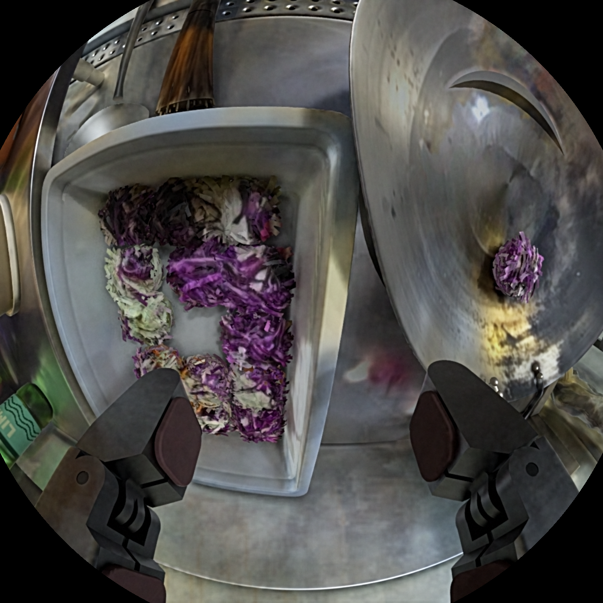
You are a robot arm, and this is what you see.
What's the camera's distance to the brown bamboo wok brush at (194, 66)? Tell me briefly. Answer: The brown bamboo wok brush at (194, 66) lies at roughly 13.9 centimeters from the camera.
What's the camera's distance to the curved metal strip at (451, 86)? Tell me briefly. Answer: The curved metal strip at (451, 86) lies at roughly 11.6 centimeters from the camera.
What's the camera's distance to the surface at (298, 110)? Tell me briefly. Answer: The surface at (298, 110) lies at roughly 9.9 centimeters from the camera.
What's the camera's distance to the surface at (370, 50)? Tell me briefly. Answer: The surface at (370, 50) lies at roughly 6.7 centimeters from the camera.
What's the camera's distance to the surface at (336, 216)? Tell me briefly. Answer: The surface at (336, 216) lies at roughly 12.2 centimeters from the camera.
